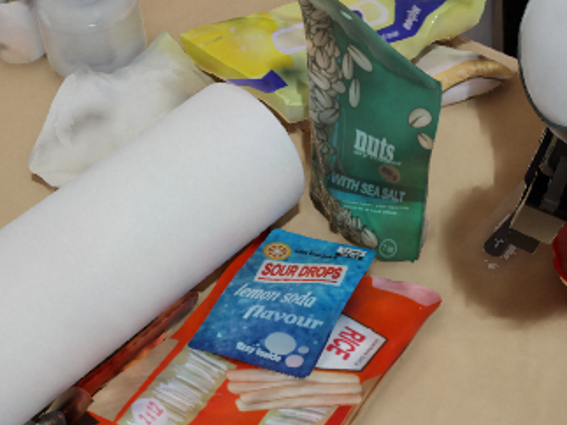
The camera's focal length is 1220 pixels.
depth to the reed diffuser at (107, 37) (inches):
39.0
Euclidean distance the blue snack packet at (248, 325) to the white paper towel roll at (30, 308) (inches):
5.7
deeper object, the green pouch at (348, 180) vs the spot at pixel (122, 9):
spot at pixel (122, 9)
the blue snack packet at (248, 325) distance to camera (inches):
31.6
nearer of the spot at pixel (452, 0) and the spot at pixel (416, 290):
spot at pixel (416, 290)
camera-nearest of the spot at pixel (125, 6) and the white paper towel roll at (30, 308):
white paper towel roll at (30, 308)
